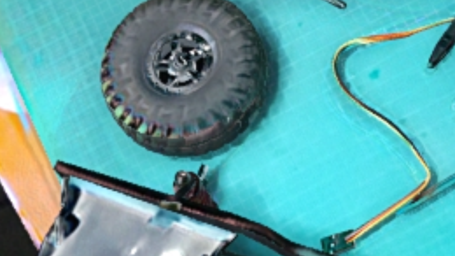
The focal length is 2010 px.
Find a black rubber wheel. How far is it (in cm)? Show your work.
Location: (186, 99)
Edges: (110, 110), (258, 36)
Size in pixels = √((258 − 110)² + (110 − 36)²) = 165 px
Physical size ≈ 7.5 cm
Distance from the camera = focal length × physical size / size in pixels = 2010 × 7.5 / 165 = 91.4 cm
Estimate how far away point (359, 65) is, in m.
0.925
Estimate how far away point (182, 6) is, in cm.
92.2
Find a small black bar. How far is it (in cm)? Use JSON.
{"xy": [436, 56], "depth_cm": 91.5}
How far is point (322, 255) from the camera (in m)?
0.836
